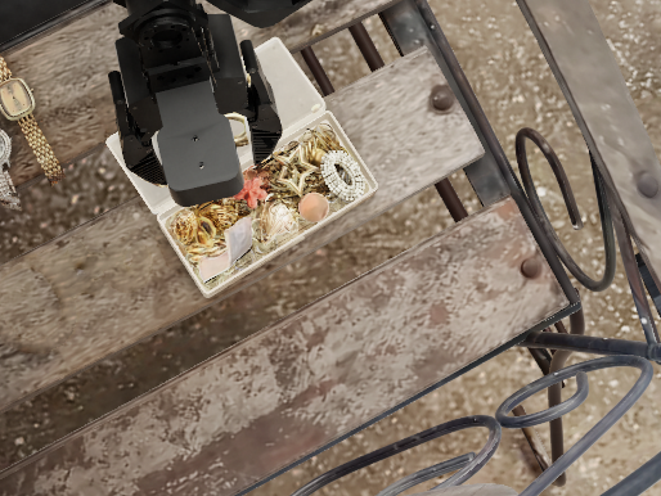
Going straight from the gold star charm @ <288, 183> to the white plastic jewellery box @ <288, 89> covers 0.07m.
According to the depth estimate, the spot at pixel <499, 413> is 1.57m from the camera.
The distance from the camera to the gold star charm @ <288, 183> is 1.74m.
